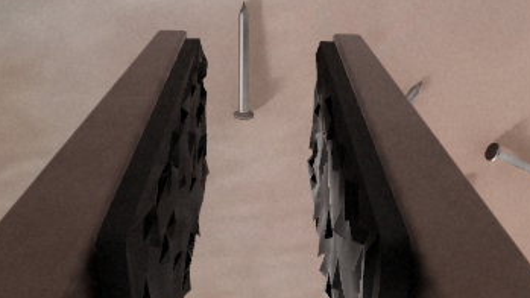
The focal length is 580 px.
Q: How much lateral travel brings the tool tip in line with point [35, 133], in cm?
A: left 5.1
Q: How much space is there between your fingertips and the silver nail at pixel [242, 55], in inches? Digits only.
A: 1.4
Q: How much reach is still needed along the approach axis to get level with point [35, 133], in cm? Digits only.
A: 3.8
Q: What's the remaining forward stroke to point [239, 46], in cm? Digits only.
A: 3.7
